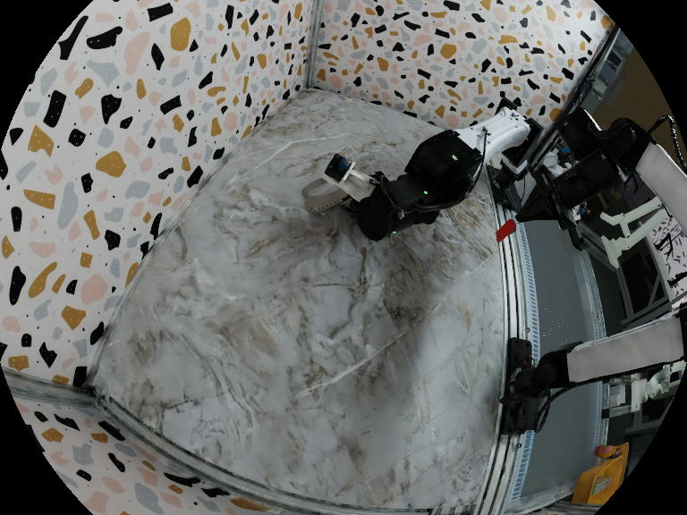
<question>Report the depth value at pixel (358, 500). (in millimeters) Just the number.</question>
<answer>237</answer>
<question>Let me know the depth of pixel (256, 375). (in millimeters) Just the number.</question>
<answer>315</answer>
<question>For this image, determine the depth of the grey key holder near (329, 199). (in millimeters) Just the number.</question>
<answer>503</answer>
